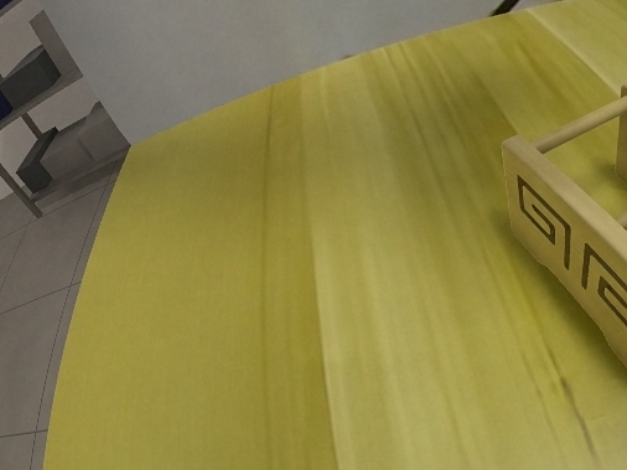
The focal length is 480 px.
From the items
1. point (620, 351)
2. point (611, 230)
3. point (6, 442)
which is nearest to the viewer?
point (611, 230)

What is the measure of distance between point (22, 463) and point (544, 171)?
1.687 m

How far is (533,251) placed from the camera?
0.203m

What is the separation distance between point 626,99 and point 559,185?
6.8 centimetres

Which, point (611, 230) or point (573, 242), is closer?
point (611, 230)

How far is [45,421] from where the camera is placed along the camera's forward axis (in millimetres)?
1320

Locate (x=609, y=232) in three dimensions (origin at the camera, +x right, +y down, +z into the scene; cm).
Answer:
(9.5, -0.1, 13.3)

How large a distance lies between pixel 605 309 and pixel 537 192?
0.175 ft

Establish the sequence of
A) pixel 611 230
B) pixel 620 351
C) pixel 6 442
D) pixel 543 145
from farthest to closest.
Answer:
pixel 6 442
pixel 543 145
pixel 620 351
pixel 611 230

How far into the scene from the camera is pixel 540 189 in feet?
0.542

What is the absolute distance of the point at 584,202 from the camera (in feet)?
0.475

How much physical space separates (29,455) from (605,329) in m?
1.658

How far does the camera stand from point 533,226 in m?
0.190

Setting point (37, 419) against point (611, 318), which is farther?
point (37, 419)

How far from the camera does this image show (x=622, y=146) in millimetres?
199

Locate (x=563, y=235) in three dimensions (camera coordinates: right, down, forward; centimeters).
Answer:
(9.5, 0.0, 16.4)

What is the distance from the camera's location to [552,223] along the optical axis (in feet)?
0.569

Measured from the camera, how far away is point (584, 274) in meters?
0.163

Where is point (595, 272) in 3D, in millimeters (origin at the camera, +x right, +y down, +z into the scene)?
(101, 14, 150)

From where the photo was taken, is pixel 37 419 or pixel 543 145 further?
pixel 37 419

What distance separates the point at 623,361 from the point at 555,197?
0.241 ft

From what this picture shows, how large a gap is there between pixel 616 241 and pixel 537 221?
54mm

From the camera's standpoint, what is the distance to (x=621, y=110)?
0.569 ft
